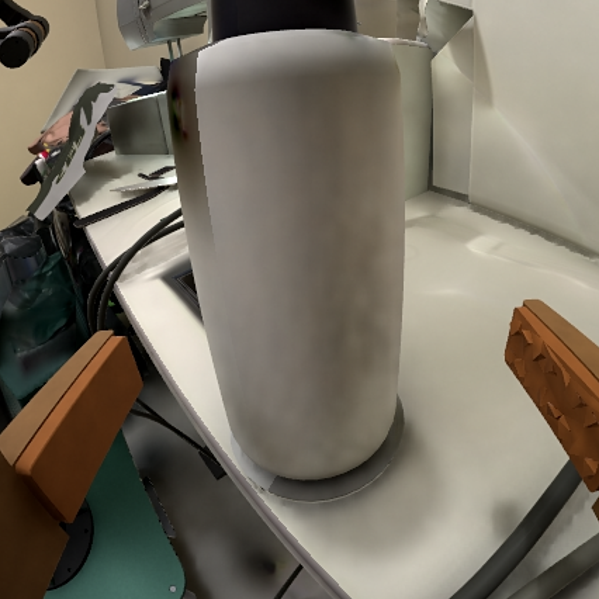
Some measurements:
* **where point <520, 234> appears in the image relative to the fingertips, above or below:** above
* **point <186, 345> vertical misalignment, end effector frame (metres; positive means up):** -0.05
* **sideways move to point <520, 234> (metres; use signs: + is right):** +0.13
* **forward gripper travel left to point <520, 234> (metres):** 0.15
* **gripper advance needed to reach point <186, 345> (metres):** 0.07
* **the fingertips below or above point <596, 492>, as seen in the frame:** above
